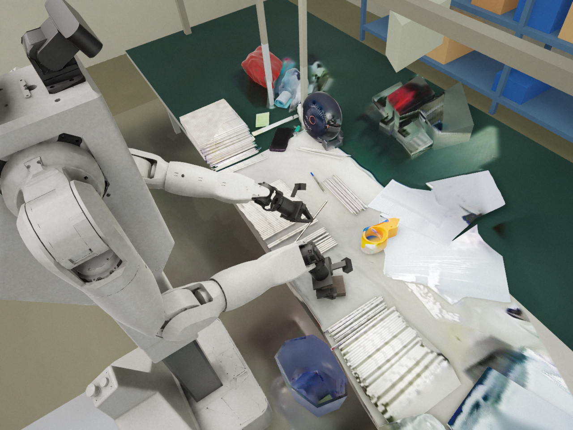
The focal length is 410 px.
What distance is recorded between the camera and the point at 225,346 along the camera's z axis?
5.941ft

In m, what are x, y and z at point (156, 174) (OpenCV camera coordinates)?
(-0.405, -0.126, 1.281)

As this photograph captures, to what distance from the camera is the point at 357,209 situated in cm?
163.8

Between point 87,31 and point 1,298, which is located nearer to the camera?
point 87,31

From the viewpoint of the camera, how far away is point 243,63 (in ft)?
7.801

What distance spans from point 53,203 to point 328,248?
3.490 ft

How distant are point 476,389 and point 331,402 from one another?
62.2 centimetres

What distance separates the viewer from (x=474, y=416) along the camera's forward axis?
111.9 cm

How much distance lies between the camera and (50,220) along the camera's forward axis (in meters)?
0.588

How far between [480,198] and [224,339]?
122.0 cm

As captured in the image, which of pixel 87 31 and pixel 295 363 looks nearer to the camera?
pixel 87 31

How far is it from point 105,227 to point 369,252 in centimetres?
105.6

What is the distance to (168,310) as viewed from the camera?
93.7cm

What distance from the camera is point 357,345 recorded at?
1275 millimetres

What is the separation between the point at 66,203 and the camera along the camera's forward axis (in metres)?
0.599

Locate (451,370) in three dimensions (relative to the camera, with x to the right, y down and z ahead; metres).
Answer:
(0.481, 0.452, 1.198)

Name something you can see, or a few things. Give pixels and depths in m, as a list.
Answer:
- white paper sheets [471, 201]: 1.596 m
- silver rods [399, 384]: 1.179 m
- dark desk fan [323, 111]: 1.783 m
- blue container [312, 384]: 1.898 m
- plastic sheet [446, 273]: 1.423 m

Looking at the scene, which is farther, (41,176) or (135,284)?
(135,284)
